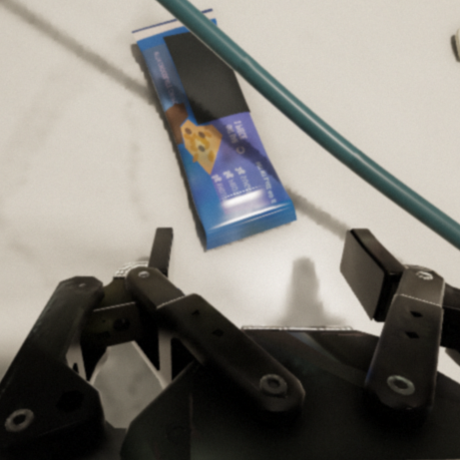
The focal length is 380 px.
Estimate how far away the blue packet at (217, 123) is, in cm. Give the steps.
Physical size ≈ 4.4 cm
Edges: (174, 139), (249, 113)
Apparent size = √((249 - 174)² + (139 - 113)²) = 79 px
Distance from the camera = focal length · physical size / apparent size = 380 · 4.4 / 79 = 21.2 cm
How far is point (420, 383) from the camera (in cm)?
7.4
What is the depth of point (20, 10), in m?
0.237
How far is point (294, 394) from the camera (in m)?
0.072
